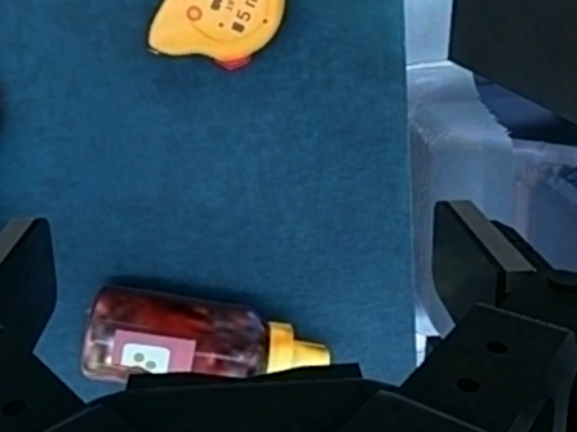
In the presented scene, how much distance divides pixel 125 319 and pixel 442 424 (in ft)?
1.25

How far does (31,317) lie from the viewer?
0.13 metres

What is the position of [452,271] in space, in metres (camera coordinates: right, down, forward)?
(0.033, 0.010, 0.141)

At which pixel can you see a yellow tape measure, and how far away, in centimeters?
(202,1), 37.1 centimeters

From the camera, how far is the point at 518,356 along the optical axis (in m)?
0.08

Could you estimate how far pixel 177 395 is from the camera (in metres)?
0.09

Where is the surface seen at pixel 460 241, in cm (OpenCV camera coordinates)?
(3.3, 0.4, 13.4)

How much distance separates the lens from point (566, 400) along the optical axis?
93mm

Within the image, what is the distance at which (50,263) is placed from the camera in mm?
147

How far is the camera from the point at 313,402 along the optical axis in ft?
0.28

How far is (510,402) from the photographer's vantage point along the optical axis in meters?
0.07

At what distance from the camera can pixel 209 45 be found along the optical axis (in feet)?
1.26
